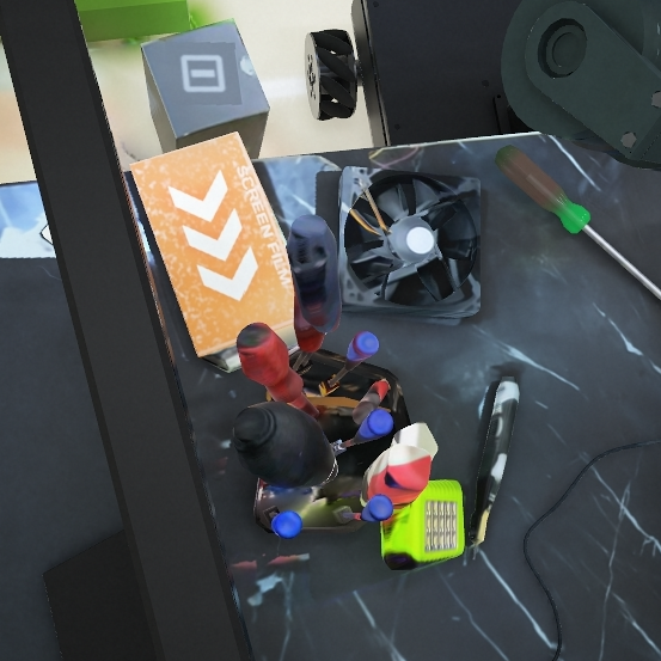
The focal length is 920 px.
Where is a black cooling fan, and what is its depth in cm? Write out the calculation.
Location: (420, 251)
Endpoints: (337, 239), (480, 244)
Span in pixels = sqrt((480 - 337)**2 + (244 - 239)**2) = 143 px
True span ~ 12.8 cm
Depth = focal length * true span / span in pixels = 920 * 12.8 / 143 = 82.3 cm
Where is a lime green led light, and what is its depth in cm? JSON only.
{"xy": [410, 544], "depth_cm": 66.3}
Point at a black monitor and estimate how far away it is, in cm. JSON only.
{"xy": [173, 551], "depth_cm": 32.2}
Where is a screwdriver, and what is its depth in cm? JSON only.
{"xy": [509, 160], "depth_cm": 83.7}
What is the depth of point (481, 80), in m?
1.542
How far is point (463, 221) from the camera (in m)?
0.825
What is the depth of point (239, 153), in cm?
80.6
